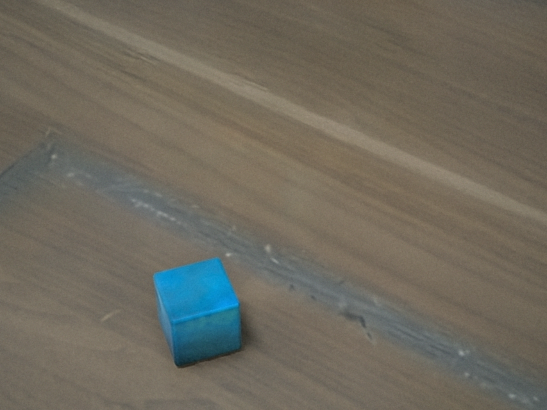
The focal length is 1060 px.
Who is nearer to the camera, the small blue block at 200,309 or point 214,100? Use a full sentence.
Comparing how far the small blue block at 200,309 and point 214,100 are from the camera, the nearer is the small blue block at 200,309.
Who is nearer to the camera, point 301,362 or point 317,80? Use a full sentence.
Comparing how far point 301,362 and point 317,80 are from the camera, the nearer is point 301,362.
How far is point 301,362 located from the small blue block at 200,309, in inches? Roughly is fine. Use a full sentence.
The actual distance between point 301,362 and the small blue block at 200,309 is close to 2 in.
